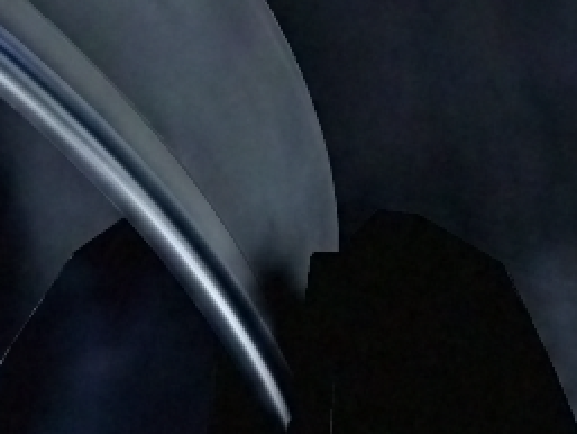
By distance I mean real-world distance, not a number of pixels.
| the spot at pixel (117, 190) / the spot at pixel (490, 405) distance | 2.3 cm |
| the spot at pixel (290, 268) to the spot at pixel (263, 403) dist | 1.4 cm |
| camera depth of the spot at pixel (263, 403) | 7.1 cm |
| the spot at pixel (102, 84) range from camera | 6.6 cm |
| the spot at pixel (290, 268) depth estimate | 8.4 cm |
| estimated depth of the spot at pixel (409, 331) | 7.5 cm |
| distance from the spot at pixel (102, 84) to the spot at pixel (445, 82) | 5.1 cm |
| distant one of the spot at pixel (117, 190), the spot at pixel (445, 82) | the spot at pixel (445, 82) |
